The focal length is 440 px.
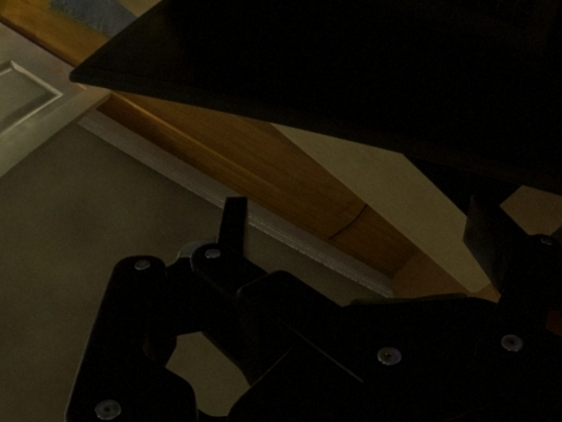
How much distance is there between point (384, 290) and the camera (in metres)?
1.79

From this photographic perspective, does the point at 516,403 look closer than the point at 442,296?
Yes

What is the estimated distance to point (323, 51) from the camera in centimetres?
24.8

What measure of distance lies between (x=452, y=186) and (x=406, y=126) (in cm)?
29.4

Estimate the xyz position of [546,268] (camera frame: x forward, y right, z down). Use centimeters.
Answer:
(9.7, 6.7, 1.6)

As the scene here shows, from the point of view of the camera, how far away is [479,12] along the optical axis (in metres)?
0.35

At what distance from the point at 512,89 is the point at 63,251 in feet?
3.56

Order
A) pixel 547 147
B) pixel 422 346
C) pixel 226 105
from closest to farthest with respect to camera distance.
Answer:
1. pixel 422 346
2. pixel 226 105
3. pixel 547 147

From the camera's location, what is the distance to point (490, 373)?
7.4 cm

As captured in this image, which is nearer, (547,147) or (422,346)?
(422,346)

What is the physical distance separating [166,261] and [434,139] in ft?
3.76

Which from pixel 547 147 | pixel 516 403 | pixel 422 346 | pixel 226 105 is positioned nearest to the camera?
pixel 516 403

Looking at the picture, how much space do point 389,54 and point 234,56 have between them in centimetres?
10.9

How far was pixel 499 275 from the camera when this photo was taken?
13.4 cm

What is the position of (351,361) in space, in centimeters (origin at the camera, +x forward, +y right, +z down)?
(7.4, 1.2, 2.7)

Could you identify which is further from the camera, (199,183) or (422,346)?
(199,183)

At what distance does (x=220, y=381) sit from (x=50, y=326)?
0.43 meters

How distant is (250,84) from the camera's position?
19.9 centimetres

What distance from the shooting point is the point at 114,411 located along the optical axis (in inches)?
2.62

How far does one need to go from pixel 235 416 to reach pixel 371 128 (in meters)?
0.15

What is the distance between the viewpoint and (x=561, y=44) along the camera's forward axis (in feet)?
1.19

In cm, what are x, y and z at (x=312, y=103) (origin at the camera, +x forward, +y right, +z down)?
(19.6, 1.4, -4.9)

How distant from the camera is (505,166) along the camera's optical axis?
0.627 ft
